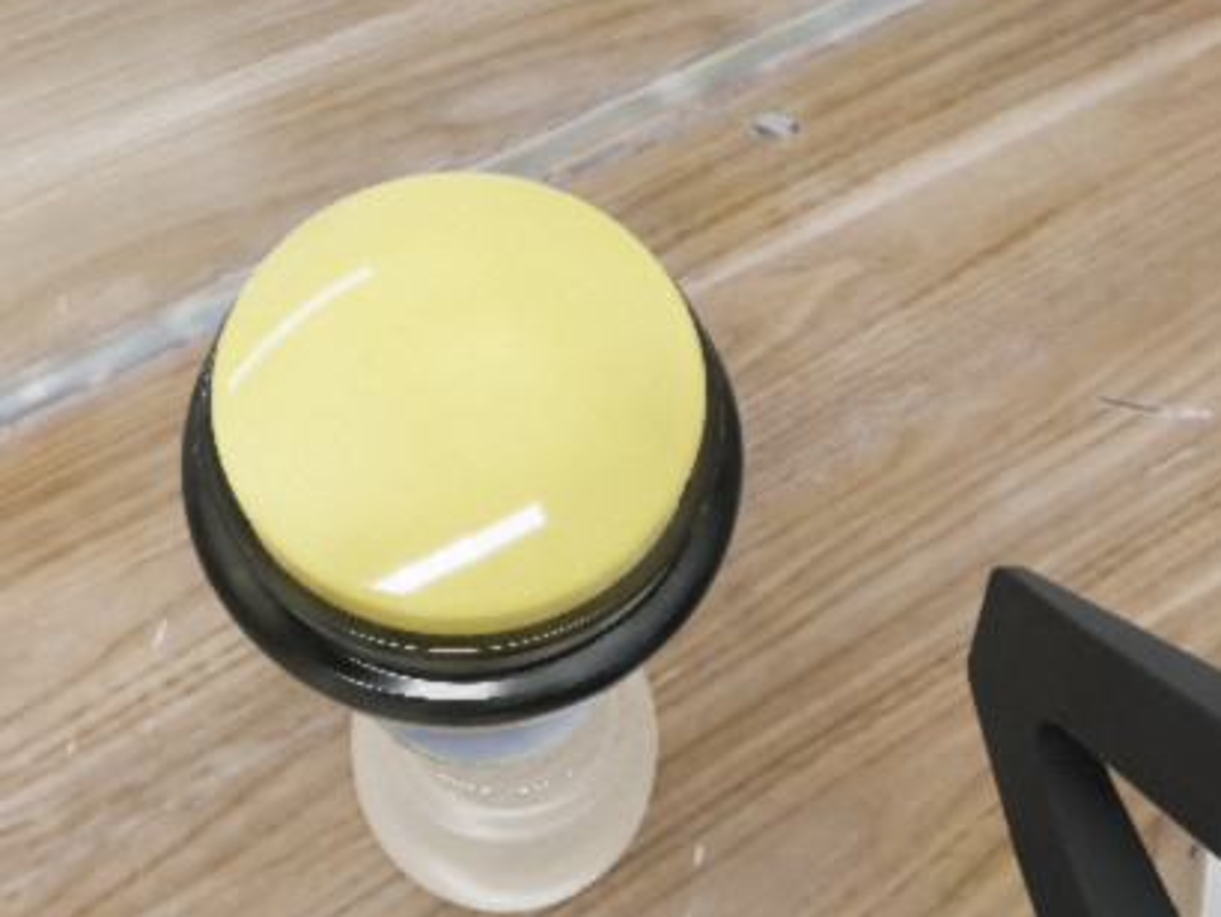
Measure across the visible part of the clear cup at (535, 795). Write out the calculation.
Physical size ≈ 7.9 cm
Edge pixels: (369, 822), (651, 778)
Size in pixels = √((651 − 369)² + (822 − 778)²) = 285 px
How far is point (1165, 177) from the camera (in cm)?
47.6
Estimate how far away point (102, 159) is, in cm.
48.6
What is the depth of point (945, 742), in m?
0.379
